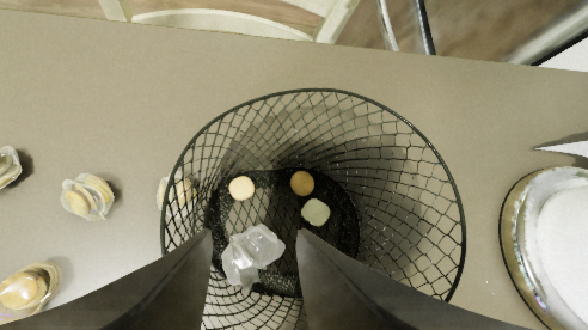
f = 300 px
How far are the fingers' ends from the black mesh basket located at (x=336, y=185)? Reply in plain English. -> The Euclidean distance from the gripper fingertips to the black mesh basket located at (x=336, y=185) is 0.212m.
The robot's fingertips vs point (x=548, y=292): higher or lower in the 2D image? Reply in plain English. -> In the 2D image, the robot's fingertips appear higher than point (x=548, y=292).
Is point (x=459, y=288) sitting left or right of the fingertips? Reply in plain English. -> In the photo, point (x=459, y=288) is found to the right of the gripper.
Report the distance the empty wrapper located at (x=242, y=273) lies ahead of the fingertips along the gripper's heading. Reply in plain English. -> The empty wrapper lies ahead of the gripper tips, along the gripper axis, by 0.074m.
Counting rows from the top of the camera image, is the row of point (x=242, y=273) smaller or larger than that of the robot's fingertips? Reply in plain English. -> The row number is larger for point (x=242, y=273).
